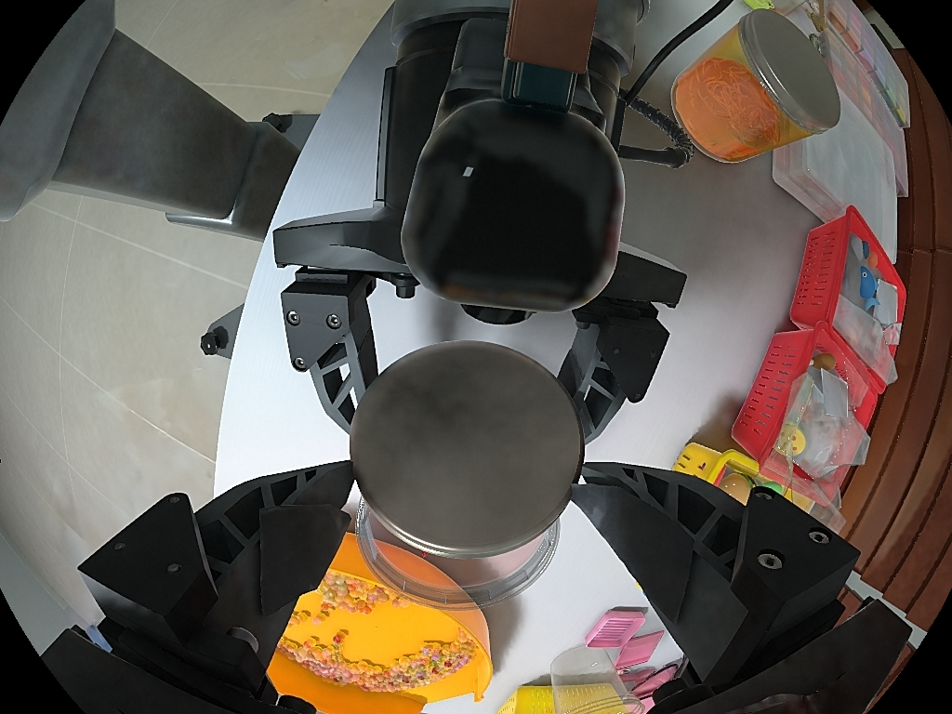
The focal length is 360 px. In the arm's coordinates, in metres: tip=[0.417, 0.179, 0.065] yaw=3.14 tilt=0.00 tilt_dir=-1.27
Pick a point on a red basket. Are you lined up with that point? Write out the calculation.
Red basket: at (802, 313)
Where the gripper would land: (464, 429)
Offset right in the picture ≈ 0.267 m
Offset up in the picture ≈ 0.063 m
Picture right, in the arm's axes = (cos(yaw), sin(yaw)) = (cos(3.14), sin(3.14)) = (-1.000, 0.002)
Picture up, in the arm's axes = (-sin(yaw), cos(yaw)) = (-0.002, -1.000)
Move = offset right × picture right + offset up × picture up = 0.267 × (-1.000, 0.002) + 0.063 × (-0.002, -1.000) = (-0.267, -0.062) m
New position = tip + move = (0.417, 0.179) + (-0.267, -0.062) = (0.150, 0.117) m
Length of the move = √((-0.267)² + (-0.062)²) = 0.274 m
Lined up (within 0.02 m)? 0.274 ≥ 0.02, so no
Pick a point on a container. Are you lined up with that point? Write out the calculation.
Container: at (829, 439)
Where the gripper would land: (464, 429)
Offset right in the picture ≈ 0.271 m
Offset up in the picture ≈ -0.027 m
Picture right, in the arm's axes = (cos(yaw), sin(yaw)) = (cos(3.14), sin(3.14)) = (-1.000, 0.002)
Picture up, in the arm's axes = (-sin(yaw), cos(yaw)) = (-0.002, -1.000)
Move = offset right × picture right + offset up × picture up = 0.271 × (-1.000, 0.002) + (-0.027) × (-0.002, -1.000) = (-0.271, 0.028) m
New position = tip + move = (0.417, 0.179) + (-0.271, 0.028) = (0.146, 0.207) m
Length of the move = √((-0.271)² + 0.028²) = 0.272 m
Lined up (within 0.02 m)? 0.272 ≥ 0.02, so no
